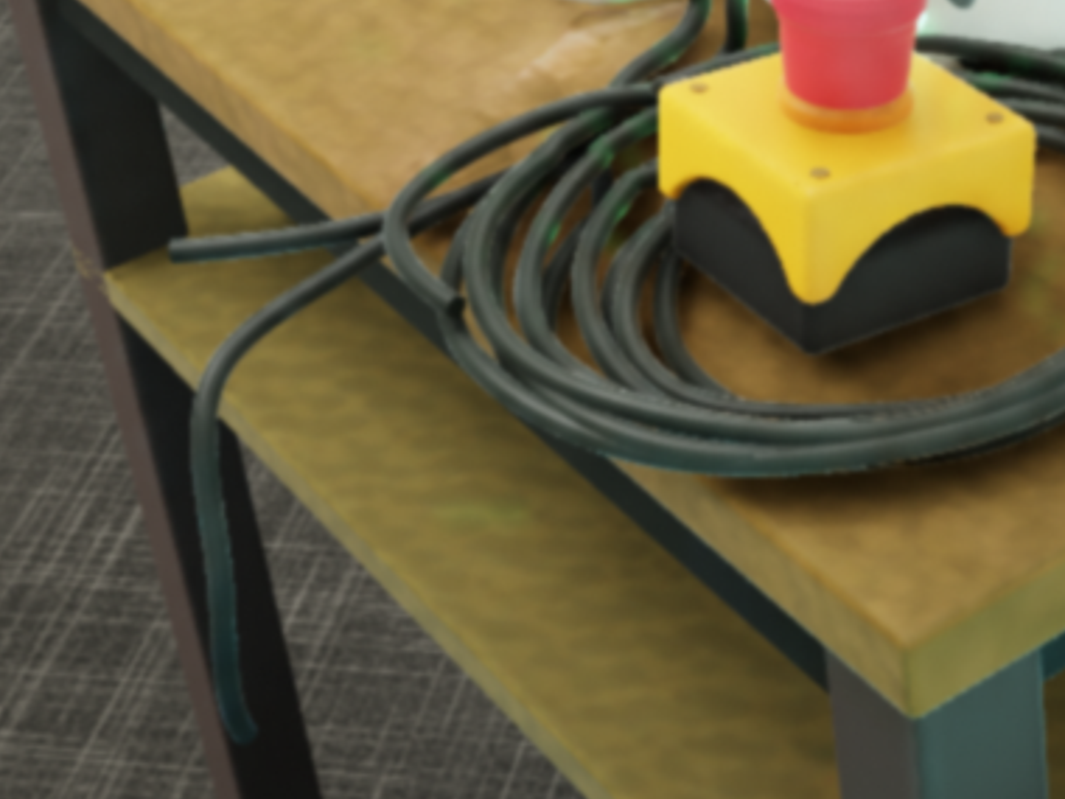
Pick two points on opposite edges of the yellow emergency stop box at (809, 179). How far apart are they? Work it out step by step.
Actual size ≈ 8.9 cm
Opposite edges: (689, 262), (956, 78)
Apparent size = √((956 - 689)² + (262 - 78)²) = 324 px
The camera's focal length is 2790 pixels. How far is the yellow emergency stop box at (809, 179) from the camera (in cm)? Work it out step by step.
Distance = focal length · actual size / apparent size = 2790 · 8.9 / 324 = 76.6 cm
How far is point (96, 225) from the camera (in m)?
1.148
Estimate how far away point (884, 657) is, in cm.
66.2
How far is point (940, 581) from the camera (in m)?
0.668
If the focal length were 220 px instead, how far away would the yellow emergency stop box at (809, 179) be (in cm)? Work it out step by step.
Distance = focal length · actual size / apparent size = 220 · 8.9 / 324 = 6.0 cm
